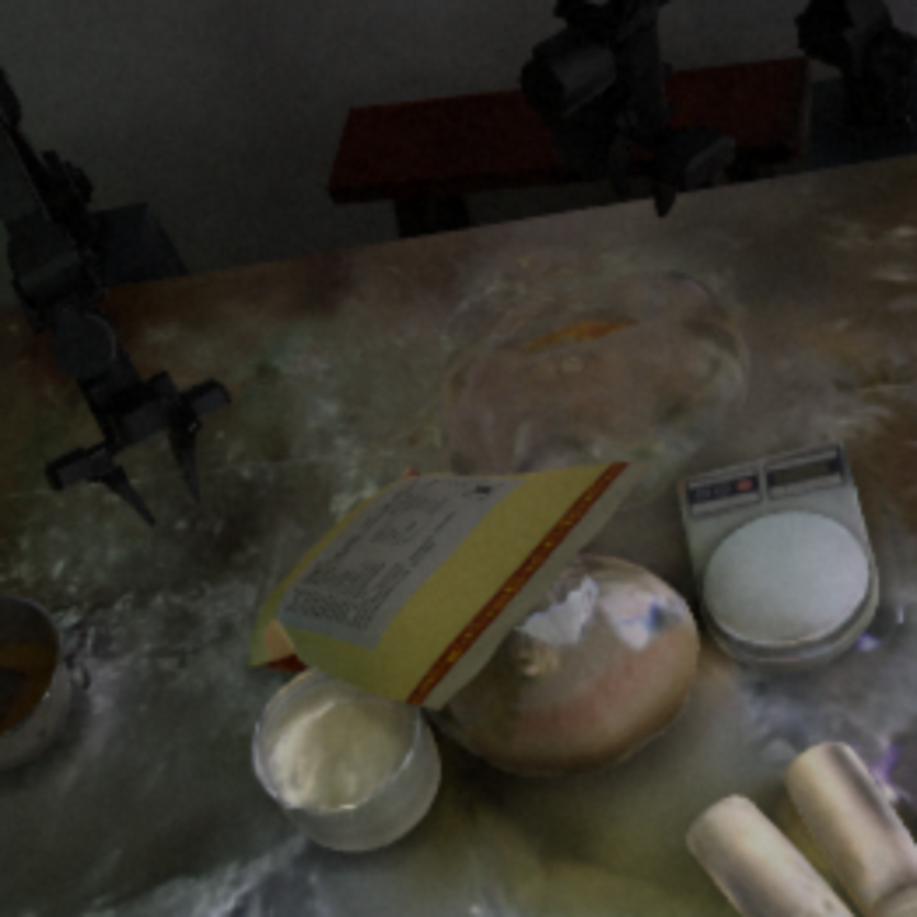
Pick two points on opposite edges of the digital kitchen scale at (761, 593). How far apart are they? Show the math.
Real span: about 14.9 cm
Edge pixels: (697, 585), (867, 541)
Span in the image = sqrt((867 - 697)^2 + (585 - 541)^2) = 176 px
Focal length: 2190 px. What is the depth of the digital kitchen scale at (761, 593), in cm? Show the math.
Depth = focal length * real span / span in the image = 2190 * 14.9 / 176 = 185.4 cm
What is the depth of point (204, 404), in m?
2.077
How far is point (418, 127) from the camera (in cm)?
273.5
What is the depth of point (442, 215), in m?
2.915
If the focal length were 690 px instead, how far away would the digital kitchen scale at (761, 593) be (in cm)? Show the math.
Depth = focal length * real span / span in the image = 690 * 14.9 / 176 = 58.4 cm
